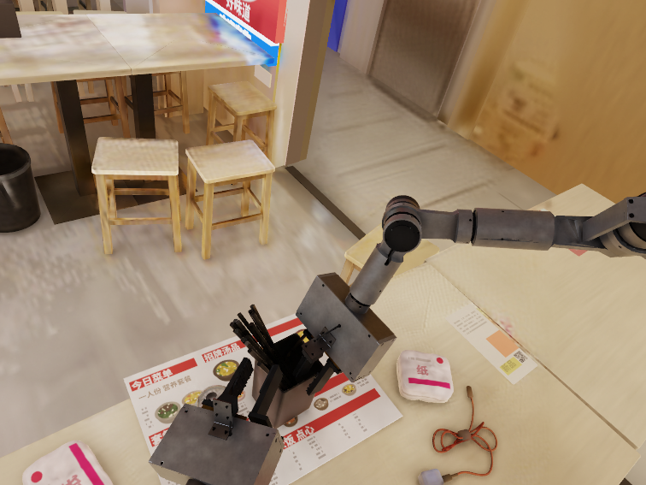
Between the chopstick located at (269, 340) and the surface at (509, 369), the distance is 0.6m.
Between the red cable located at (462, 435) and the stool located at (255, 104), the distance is 2.0m.
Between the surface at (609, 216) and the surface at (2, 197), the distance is 2.1m.
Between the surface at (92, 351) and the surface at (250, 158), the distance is 1.0m.
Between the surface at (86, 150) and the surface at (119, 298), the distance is 0.8m.
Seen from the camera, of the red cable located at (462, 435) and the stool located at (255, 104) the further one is the stool.
